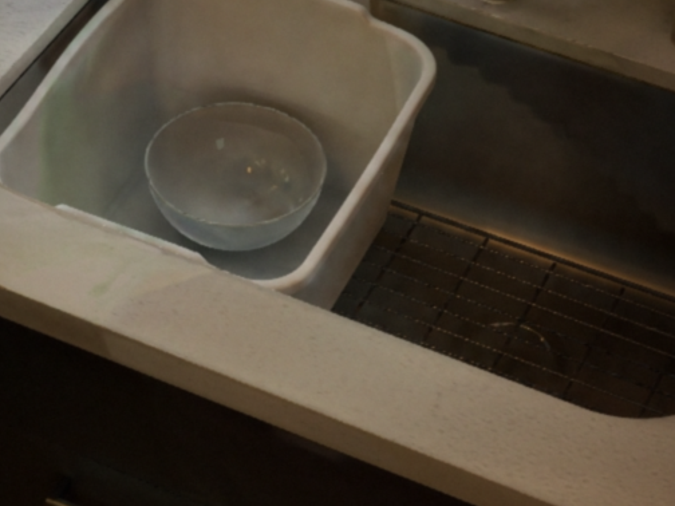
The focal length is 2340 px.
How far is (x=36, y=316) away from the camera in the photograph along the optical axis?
185.8 centimetres

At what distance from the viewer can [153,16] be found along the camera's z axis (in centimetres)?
222.6

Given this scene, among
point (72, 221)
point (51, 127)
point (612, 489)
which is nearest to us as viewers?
point (612, 489)

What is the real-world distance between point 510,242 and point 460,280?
2.81 inches

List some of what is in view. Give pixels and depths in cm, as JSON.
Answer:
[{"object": "bowl", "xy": [267, 181], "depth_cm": 225.3}]

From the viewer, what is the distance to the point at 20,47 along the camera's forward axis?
81.17 inches

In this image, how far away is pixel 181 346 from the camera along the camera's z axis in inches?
71.60

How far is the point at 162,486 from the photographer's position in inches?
77.27

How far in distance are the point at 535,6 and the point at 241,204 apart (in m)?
0.342

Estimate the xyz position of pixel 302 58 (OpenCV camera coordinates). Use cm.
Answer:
(-3.3, -18.4, 221.2)

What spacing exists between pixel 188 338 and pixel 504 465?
10.60 inches

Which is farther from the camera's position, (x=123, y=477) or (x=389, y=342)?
(x=123, y=477)

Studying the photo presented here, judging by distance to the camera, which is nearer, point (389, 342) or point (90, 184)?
point (389, 342)

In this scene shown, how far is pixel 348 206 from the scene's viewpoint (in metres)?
1.988

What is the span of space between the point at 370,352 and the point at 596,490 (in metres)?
0.213

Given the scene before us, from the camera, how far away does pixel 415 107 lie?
208.5 centimetres

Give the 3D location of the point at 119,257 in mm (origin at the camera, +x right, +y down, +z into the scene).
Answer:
(-175, 4, 1884)

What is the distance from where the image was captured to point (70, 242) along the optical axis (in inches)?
74.52
